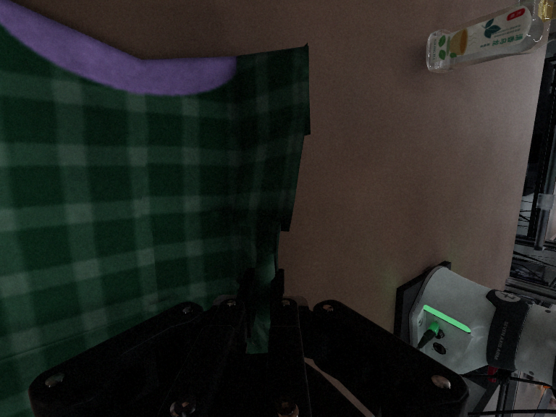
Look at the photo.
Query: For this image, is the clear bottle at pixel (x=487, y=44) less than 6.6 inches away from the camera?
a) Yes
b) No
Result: b)
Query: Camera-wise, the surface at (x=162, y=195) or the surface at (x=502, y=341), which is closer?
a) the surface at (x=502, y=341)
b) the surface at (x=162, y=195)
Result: b)
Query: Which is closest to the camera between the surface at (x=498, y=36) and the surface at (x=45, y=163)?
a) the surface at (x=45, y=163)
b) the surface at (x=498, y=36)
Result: a)
